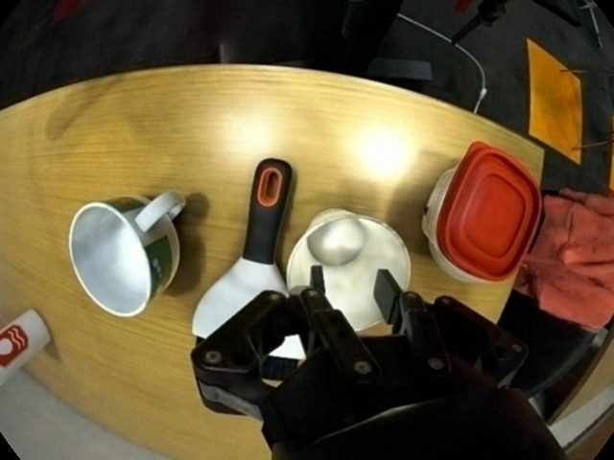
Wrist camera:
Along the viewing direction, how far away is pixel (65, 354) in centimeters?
34.9 cm

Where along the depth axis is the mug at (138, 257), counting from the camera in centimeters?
27.2 cm

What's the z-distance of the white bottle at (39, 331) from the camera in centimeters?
30.3 cm

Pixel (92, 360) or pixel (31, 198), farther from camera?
pixel (92, 360)

